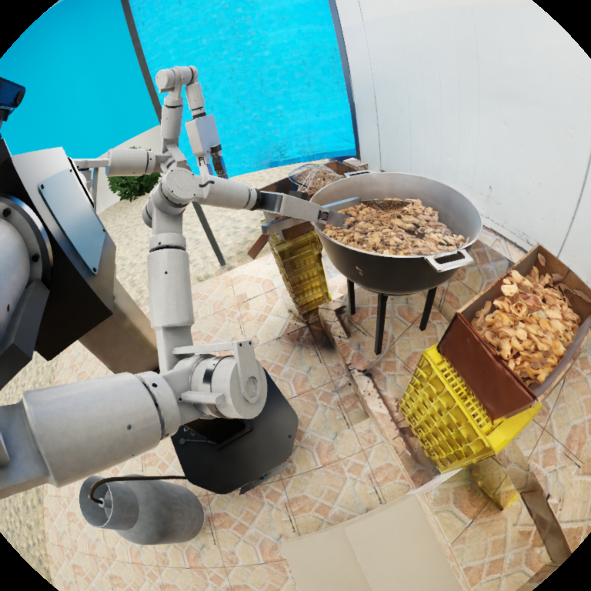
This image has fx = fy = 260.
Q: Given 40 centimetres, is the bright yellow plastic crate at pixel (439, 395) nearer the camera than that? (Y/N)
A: N
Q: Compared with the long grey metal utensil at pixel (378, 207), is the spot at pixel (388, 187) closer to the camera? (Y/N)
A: N
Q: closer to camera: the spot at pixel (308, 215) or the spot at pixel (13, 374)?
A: The spot at pixel (13, 374)
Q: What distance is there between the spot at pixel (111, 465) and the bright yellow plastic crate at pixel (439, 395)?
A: Approx. 72.0 centimetres
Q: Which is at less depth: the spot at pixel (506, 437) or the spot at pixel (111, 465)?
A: The spot at pixel (111, 465)
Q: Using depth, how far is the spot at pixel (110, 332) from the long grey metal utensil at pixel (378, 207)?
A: Approx. 85.4 centimetres
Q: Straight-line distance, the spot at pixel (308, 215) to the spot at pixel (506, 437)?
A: Approx. 70.5 centimetres
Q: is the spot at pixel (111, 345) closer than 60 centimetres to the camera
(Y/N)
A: Y
